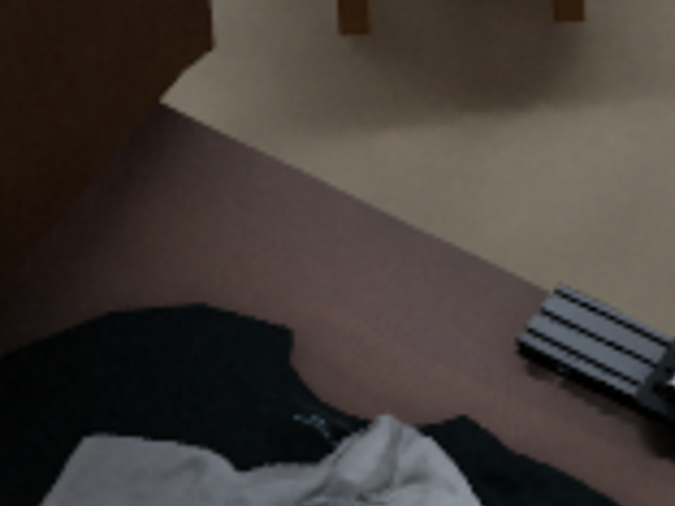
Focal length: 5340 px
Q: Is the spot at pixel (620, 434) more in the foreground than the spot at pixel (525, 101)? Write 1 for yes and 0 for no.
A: 1
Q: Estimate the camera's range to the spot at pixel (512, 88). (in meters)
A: around 4.94 metres
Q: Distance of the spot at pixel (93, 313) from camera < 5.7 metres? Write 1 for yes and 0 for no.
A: 1
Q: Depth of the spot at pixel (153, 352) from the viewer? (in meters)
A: around 3.85 metres
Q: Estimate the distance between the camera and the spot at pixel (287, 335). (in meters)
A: around 3.85 metres
